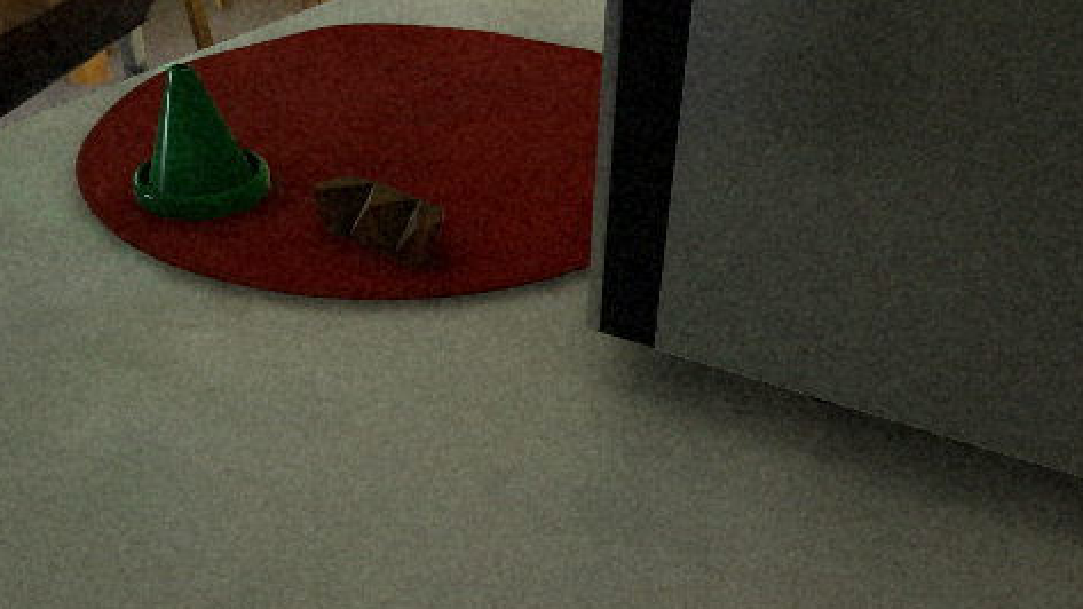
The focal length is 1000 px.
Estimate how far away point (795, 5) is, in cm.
30.9
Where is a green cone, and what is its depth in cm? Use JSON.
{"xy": [186, 188], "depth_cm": 51.9}
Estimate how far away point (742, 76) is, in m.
0.328
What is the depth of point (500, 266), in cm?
50.0
